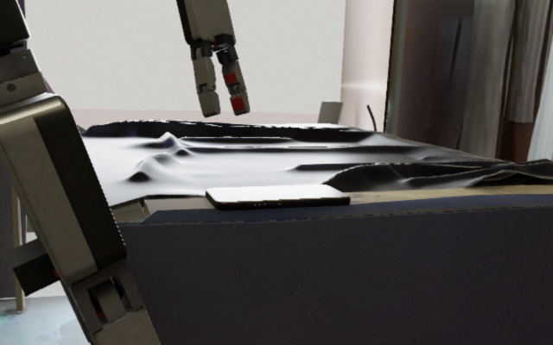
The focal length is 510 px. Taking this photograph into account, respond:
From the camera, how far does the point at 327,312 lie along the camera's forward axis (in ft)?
1.945

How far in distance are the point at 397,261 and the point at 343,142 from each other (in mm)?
780

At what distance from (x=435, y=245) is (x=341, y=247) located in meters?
0.123

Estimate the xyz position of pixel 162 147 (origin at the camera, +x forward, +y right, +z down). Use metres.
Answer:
(1.088, -0.241, -0.054)

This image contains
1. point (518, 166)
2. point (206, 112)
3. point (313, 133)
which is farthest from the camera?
point (313, 133)

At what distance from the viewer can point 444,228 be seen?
0.618 metres

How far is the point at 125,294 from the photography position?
0.342 meters

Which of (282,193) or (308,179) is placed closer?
(282,193)

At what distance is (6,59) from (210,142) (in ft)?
3.032

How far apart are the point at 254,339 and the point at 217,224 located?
141 millimetres

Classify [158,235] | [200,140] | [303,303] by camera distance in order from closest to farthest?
[158,235] → [303,303] → [200,140]

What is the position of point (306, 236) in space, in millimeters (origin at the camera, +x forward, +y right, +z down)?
(571, 33, 71)

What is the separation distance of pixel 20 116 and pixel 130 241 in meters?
0.251

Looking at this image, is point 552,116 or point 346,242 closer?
point 346,242

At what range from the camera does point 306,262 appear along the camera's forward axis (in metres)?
0.576

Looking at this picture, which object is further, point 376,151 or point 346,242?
point 376,151

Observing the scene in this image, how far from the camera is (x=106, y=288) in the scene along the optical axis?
0.336m

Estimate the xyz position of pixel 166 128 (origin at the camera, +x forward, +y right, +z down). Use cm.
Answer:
(131.4, -28.2, -11.4)

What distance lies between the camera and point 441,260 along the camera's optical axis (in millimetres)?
625

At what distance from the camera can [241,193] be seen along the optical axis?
2.040 ft

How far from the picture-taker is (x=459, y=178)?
2.670ft

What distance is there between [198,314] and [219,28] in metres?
0.755

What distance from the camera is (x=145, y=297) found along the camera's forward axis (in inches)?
20.87
